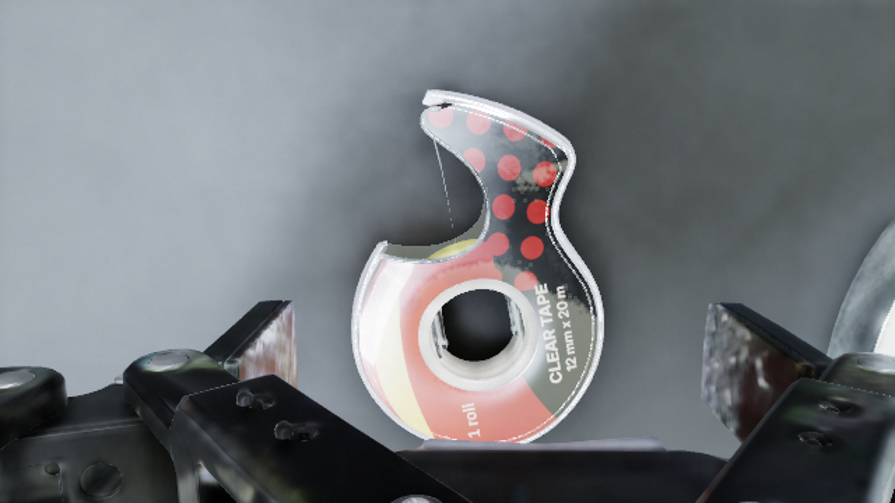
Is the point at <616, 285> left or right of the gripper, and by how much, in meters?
0.036 m to the right
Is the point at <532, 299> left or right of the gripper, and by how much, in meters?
0.011 m to the right
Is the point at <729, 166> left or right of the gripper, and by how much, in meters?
0.065 m to the right
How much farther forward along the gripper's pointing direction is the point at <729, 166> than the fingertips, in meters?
0.035 m
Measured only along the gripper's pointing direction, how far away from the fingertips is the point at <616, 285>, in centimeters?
3.5 cm
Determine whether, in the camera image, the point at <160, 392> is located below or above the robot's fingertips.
below
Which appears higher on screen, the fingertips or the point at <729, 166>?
the point at <729, 166>
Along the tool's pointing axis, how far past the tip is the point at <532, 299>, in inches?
0.6 in
